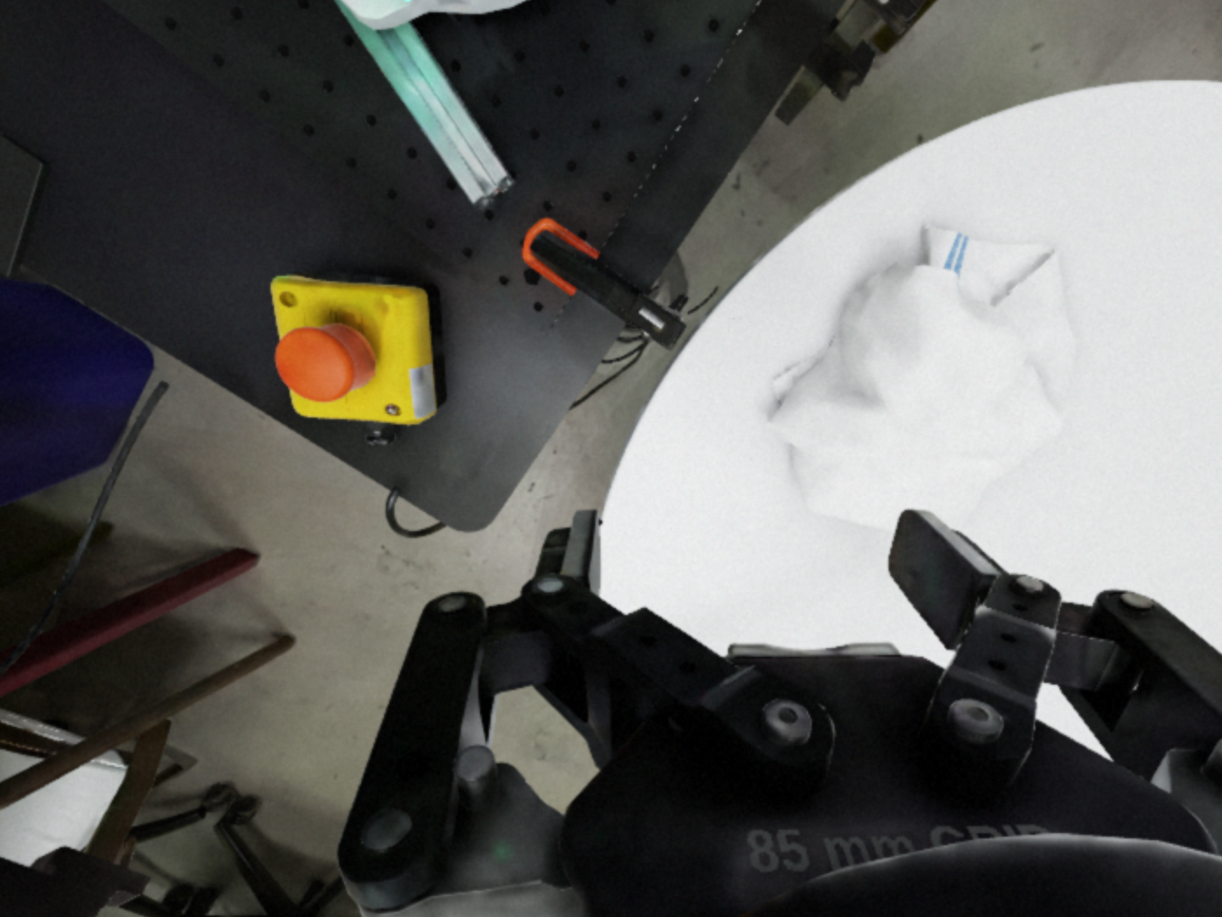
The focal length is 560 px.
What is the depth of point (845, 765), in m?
0.079
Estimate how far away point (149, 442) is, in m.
1.137
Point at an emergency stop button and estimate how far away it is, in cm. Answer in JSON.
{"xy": [388, 324], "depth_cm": 31.2}
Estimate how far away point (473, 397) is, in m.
0.388
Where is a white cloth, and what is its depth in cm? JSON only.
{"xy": [981, 324], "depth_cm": 37.0}
